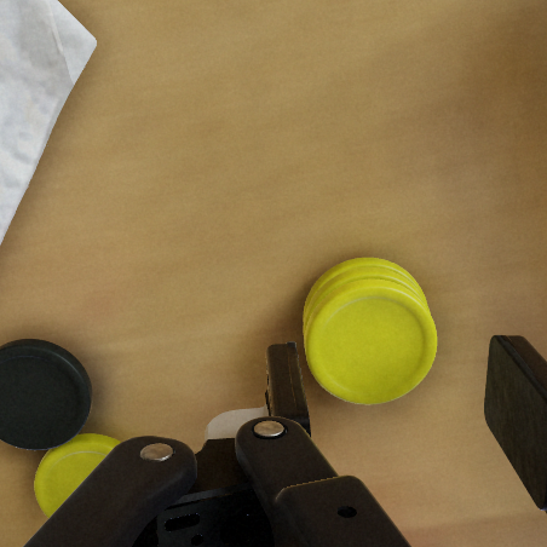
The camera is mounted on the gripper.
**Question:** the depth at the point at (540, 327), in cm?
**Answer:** 20.0 centimetres

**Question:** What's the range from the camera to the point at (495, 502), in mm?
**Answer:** 217 millimetres

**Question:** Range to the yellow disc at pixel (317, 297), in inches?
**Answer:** 7.2 inches

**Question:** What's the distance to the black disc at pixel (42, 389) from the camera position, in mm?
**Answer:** 195 millimetres

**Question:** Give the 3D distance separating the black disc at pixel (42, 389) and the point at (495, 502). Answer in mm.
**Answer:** 132 millimetres

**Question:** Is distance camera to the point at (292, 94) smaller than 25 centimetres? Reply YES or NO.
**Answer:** YES

